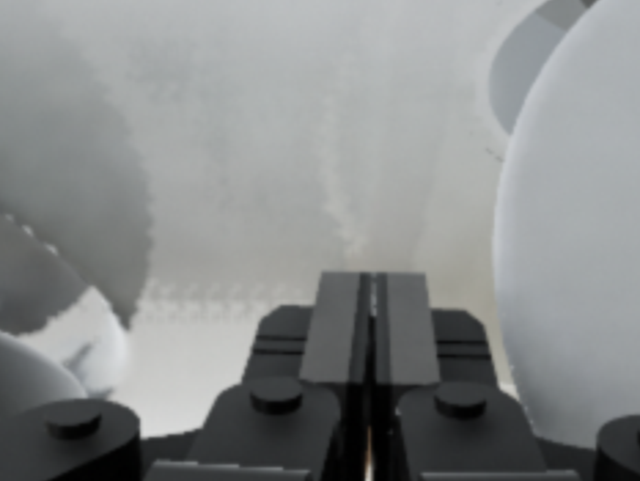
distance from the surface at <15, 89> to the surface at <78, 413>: 14 cm
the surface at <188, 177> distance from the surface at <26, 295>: 18 cm
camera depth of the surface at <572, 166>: 15 cm
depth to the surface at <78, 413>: 11 cm
